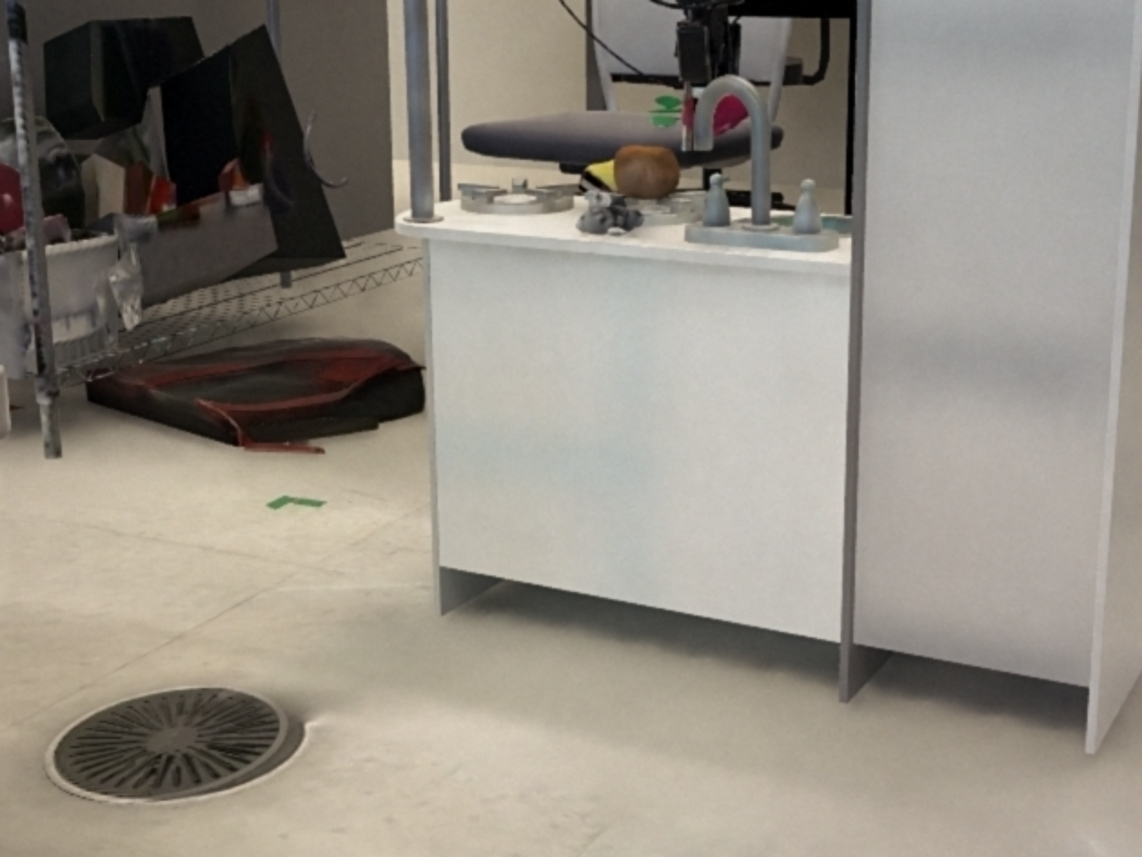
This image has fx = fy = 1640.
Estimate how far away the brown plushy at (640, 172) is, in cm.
181.1
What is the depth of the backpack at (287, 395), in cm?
274.0
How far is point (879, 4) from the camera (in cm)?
148.7
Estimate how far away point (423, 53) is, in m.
1.739
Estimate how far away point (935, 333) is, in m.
1.532
